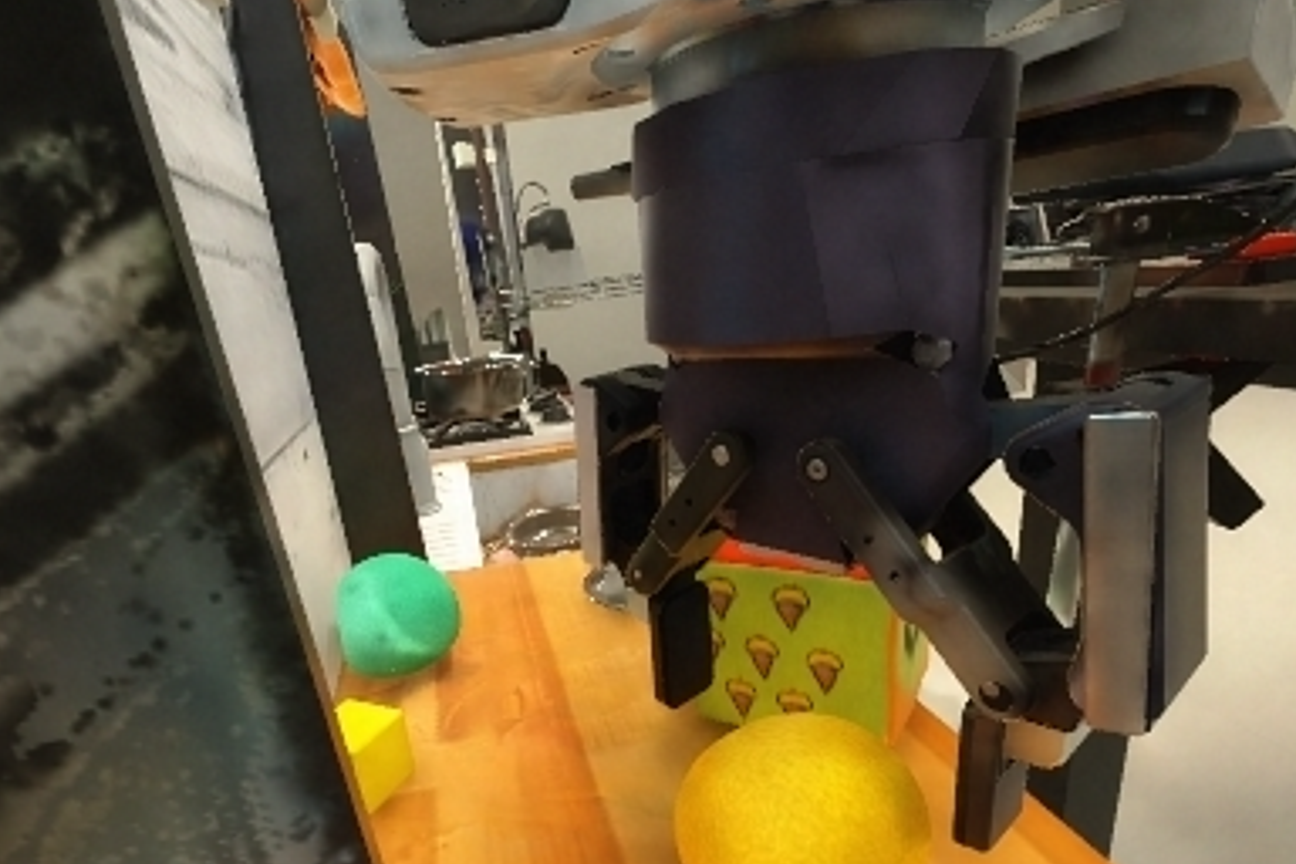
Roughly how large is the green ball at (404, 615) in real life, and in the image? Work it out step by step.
Actual size ≈ 6.0 cm
Edge pixels: (338, 615), (461, 615)
Size in pixels = 461 - 338 = 123 px
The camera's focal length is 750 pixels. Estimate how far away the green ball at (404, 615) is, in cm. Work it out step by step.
Depth = focal length * actual size / size in pixels = 750 * 6.0 / 123 = 36.6 cm
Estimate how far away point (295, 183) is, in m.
0.42
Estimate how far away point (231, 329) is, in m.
0.30
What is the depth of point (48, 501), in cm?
13.1
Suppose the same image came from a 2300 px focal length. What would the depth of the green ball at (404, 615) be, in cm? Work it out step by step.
Depth = focal length * actual size / size in pixels = 2300 * 6.0 / 123 = 112.2 cm
